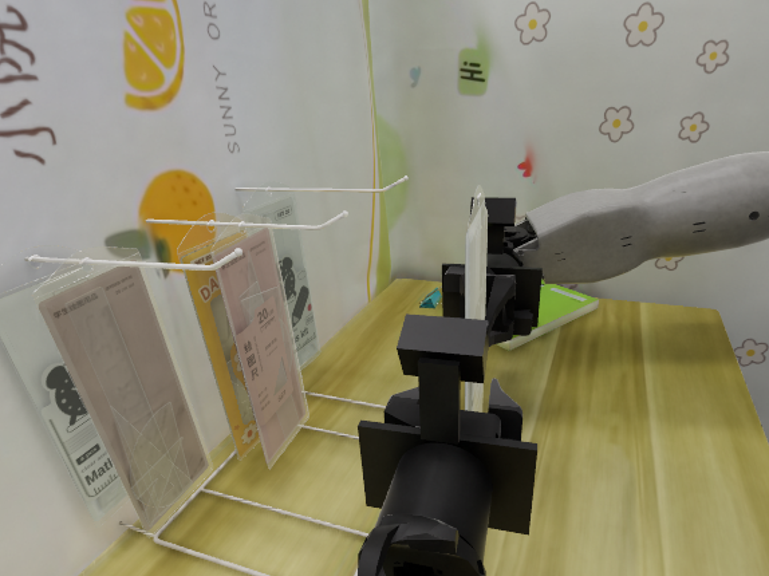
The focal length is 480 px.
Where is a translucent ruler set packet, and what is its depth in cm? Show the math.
Location: (123, 350)
Endpoints: (85, 408), (178, 363)
Span in the image = √((178 - 85)² + (408 - 363)²) = 103 px
Real span ≈ 8.1 cm
Depth = focal length · real span / span in the image = 480 · 8.1 / 103 = 37.7 cm
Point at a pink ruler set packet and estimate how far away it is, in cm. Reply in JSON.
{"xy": [279, 419], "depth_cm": 47.7}
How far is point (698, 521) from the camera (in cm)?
45.0
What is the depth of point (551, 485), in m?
0.499
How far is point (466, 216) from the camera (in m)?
0.904
